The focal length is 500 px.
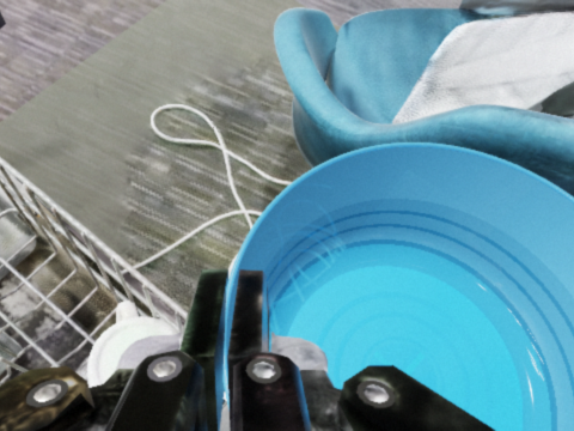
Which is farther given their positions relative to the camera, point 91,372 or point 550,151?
point 550,151

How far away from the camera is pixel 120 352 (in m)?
0.398

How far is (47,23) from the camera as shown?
1.459 meters

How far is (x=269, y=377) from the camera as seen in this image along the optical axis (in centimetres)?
8.5

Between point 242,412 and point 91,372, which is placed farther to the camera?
point 91,372

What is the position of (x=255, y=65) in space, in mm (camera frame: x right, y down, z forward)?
(-93, -440, 1475)

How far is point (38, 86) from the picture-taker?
4.433 ft

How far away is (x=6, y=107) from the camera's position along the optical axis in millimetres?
1308

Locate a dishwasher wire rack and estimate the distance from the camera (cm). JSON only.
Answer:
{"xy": [66, 214], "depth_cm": 37.2}

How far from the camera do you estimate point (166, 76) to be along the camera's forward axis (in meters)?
1.416

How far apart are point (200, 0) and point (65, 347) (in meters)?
1.242

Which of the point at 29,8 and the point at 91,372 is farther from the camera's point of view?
the point at 29,8

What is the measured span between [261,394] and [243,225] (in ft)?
3.787

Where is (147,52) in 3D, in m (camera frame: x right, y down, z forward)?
(-0.405, -0.474, 1.448)

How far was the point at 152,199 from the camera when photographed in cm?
123.2

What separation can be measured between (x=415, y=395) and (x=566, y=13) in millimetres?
967

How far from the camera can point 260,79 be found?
145.2 cm

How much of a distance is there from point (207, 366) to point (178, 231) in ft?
3.717
